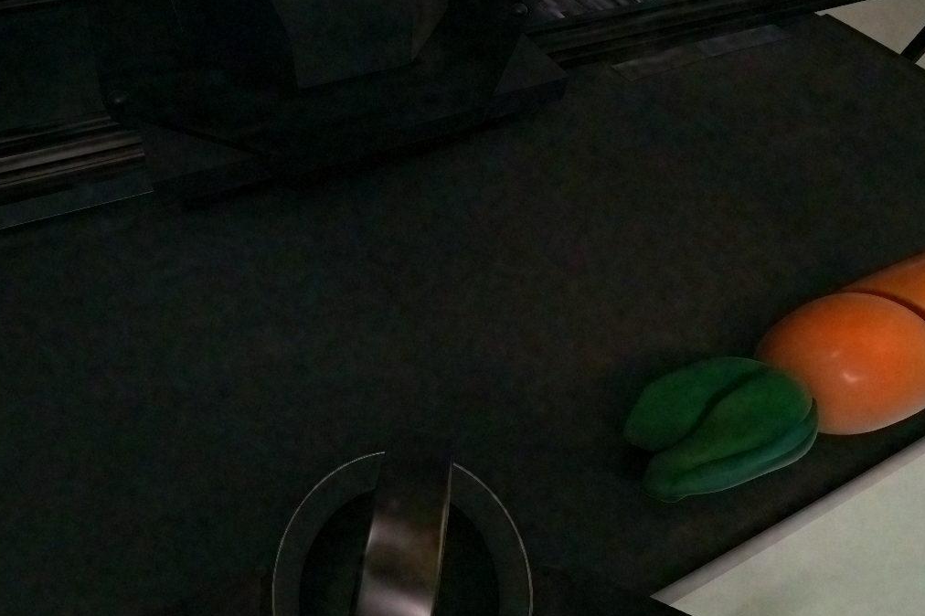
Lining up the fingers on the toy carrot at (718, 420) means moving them 9 centimetres to the right and 0 centimetres up.
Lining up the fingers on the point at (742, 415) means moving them 9 centimetres to the right and 1 centimetre up.
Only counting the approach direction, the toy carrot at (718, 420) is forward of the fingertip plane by 6 centimetres.
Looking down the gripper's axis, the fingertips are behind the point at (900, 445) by 8 centimetres.
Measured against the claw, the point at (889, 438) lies right.
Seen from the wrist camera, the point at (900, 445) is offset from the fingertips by 16 centimetres to the right.
